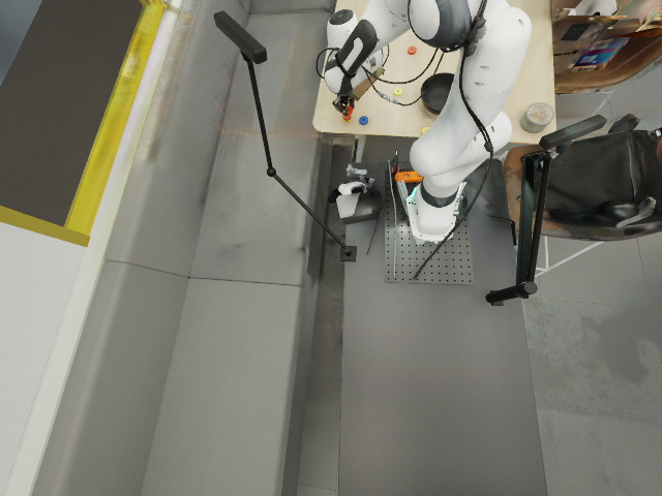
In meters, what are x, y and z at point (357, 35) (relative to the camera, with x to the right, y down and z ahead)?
(0.059, -0.477, 0.647)

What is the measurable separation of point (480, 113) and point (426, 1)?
0.231 metres

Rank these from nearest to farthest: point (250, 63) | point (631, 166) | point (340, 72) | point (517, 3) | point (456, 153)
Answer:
1. point (456, 153)
2. point (250, 63)
3. point (340, 72)
4. point (631, 166)
5. point (517, 3)

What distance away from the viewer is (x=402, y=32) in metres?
0.628

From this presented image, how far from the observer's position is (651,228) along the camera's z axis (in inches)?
41.67

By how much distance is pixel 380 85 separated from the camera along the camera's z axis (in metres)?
1.196

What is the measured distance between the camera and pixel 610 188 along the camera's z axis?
3.409ft

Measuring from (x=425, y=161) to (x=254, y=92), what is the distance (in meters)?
0.481

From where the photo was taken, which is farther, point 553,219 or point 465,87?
point 553,219

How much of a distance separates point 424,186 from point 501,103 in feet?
1.191

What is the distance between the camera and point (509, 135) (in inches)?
27.76

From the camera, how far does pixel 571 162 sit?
115.0 centimetres

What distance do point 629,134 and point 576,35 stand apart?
0.509 m

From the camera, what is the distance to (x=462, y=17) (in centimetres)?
44.7

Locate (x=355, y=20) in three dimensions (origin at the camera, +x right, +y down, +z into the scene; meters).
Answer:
(0.066, -0.616, 0.779)

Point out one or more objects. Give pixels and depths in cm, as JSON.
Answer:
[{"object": "package", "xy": [605, 43], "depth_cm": 124.3}, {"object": "grey tape roll", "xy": [539, 127], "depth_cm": 102.1}, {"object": "seat", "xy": [575, 231], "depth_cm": 118.0}]

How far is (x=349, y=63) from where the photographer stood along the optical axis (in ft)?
2.367

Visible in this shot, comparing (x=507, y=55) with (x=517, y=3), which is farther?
(x=517, y=3)
